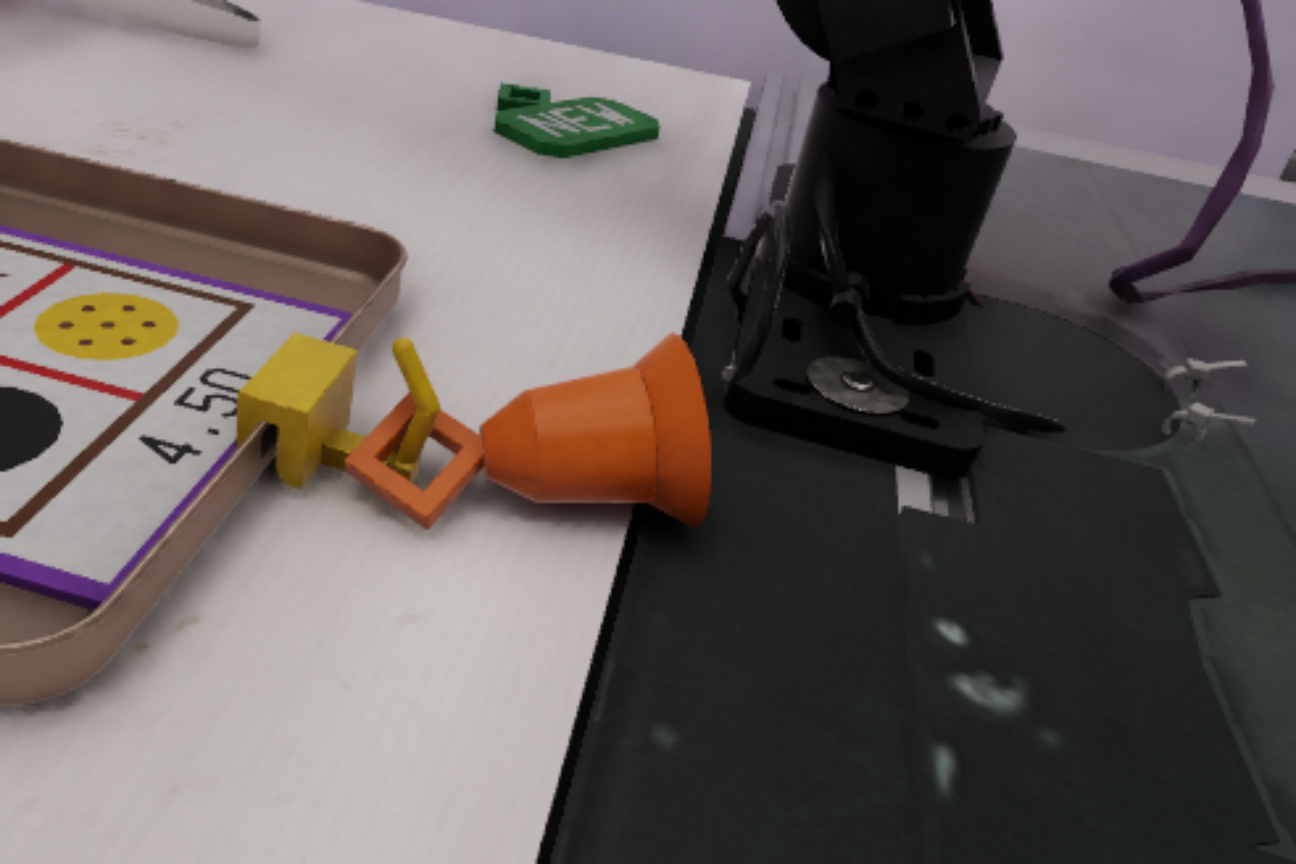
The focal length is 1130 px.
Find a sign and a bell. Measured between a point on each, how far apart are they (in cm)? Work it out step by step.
Sign: at (596, 127), depth ≈ 49.2 cm
Bell: at (644, 420), depth ≈ 24.7 cm
Offset across the image ≈ 11.9 cm
Depth offset = 49.2 - 24.7 = 24.5 cm
Straight-line distance = √(offset across the image² + depth offset²) = √(11.9² + 24.5²) = 27.2 cm
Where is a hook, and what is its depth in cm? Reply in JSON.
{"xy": [306, 425], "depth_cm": 24.6}
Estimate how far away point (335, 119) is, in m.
0.474
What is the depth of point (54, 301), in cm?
30.6
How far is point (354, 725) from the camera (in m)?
0.203
